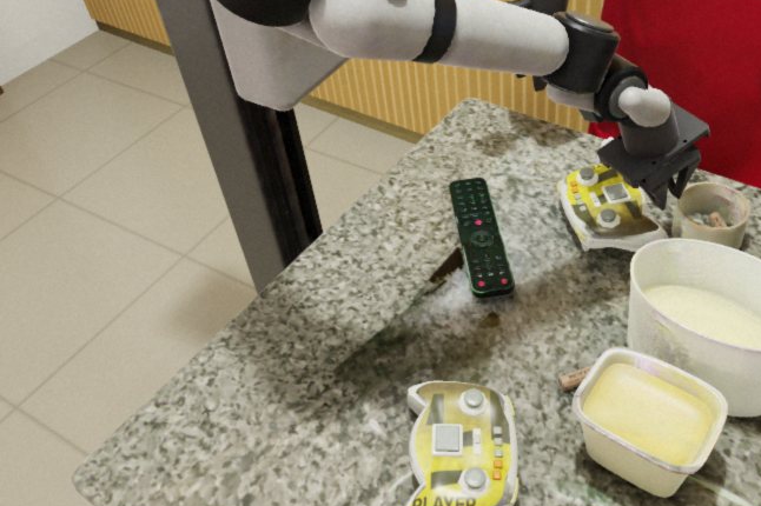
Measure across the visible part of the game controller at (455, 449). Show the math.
Actual span ≈ 9.7 cm
Edge pixels: (409, 449), (517, 449)
Apparent span = 517 − 409 = 108 px
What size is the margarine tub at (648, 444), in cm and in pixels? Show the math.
Actual span ≈ 11.1 cm
Edge pixels: (617, 474), (671, 364)
Apparent span = √((671 − 617)² + (474 − 364)²) = 123 px
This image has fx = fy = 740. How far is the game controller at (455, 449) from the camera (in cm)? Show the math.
Distance = focal length × actual span / apparent span = 740 × 9.7 / 108 = 66.5 cm
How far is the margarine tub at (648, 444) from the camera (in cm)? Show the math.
Distance = focal length × actual span / apparent span = 740 × 11.1 / 123 = 66.8 cm
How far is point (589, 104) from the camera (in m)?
0.696
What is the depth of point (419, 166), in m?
1.035
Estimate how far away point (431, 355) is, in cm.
79.5
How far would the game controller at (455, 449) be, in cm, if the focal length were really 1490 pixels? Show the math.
Distance = focal length × actual span / apparent span = 1490 × 9.7 / 108 = 133.8 cm
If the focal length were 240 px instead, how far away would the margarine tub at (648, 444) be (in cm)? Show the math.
Distance = focal length × actual span / apparent span = 240 × 11.1 / 123 = 21.7 cm
